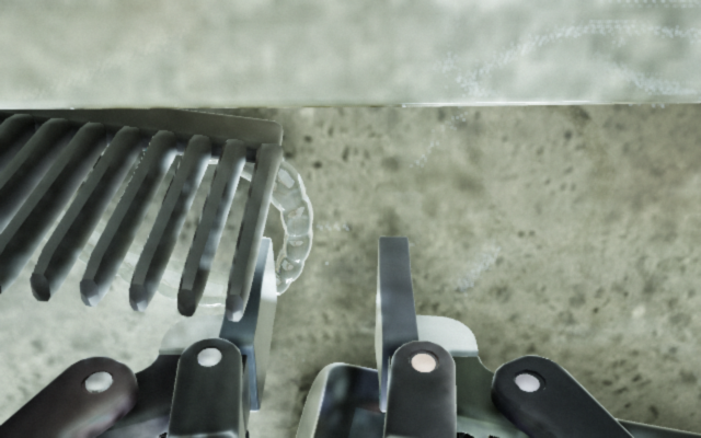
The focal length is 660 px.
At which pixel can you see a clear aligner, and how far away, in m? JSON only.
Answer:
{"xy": [296, 198], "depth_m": 0.163}

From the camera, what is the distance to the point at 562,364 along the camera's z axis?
0.629 feet

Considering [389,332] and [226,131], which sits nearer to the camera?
[389,332]

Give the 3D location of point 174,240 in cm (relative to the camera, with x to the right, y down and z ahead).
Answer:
(-3.3, 0.4, 12.3)

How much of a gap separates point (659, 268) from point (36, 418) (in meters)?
0.156

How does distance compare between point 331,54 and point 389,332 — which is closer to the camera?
point 331,54

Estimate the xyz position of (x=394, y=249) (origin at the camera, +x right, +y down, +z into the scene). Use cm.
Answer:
(1.0, 0.7, 15.6)

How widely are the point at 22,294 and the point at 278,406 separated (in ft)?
0.255

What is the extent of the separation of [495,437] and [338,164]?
78 mm

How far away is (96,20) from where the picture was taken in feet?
0.267

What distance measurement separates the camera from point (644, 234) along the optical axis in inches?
6.99

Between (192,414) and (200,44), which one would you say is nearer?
(200,44)

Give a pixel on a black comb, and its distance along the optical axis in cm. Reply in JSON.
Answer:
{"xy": [56, 139], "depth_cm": 14.2}

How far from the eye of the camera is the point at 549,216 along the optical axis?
0.575 feet

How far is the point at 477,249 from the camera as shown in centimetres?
17.8

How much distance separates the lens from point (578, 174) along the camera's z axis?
0.562 feet

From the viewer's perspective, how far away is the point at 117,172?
0.135 metres

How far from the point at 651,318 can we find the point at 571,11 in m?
0.131

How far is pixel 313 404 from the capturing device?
17.8 cm
